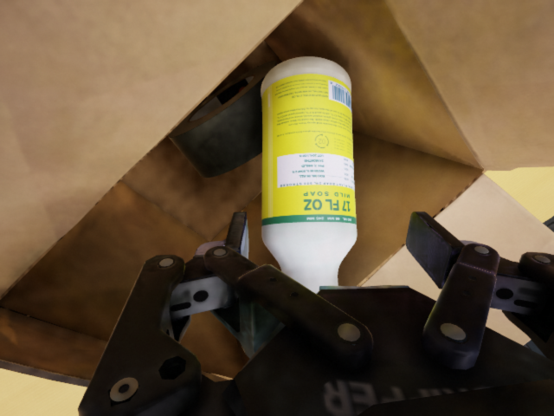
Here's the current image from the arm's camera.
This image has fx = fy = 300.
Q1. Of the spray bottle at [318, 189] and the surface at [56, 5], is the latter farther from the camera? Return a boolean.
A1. false

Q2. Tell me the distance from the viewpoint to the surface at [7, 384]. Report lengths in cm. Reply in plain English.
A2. The surface at [7, 384] sits 42.1 cm from the camera.

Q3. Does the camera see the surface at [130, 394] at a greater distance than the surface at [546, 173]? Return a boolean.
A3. false

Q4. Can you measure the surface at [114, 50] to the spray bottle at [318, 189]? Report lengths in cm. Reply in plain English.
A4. The Euclidean distance from the surface at [114, 50] to the spray bottle at [318, 189] measures 12.6 cm.

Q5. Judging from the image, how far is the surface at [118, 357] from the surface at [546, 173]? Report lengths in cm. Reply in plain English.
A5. The distance of the surface at [118, 357] from the surface at [546, 173] is about 77.6 cm.

